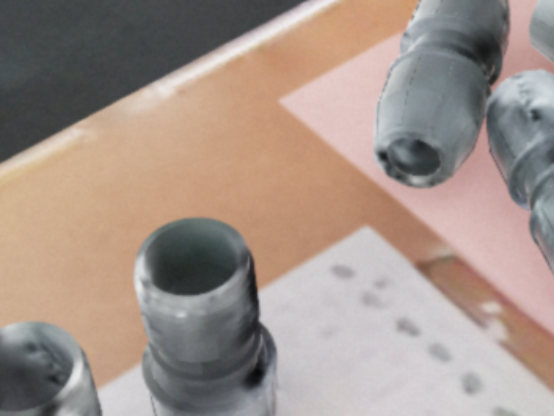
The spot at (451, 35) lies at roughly 58.1 cm from the camera.
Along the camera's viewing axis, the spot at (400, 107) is 54.8 cm out.
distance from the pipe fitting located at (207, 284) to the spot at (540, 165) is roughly 15.7 cm
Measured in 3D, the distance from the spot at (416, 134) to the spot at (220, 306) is 16.0 cm.
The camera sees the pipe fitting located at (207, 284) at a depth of 44.7 cm.
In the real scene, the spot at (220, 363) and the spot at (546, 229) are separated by 14.8 cm, point to point.
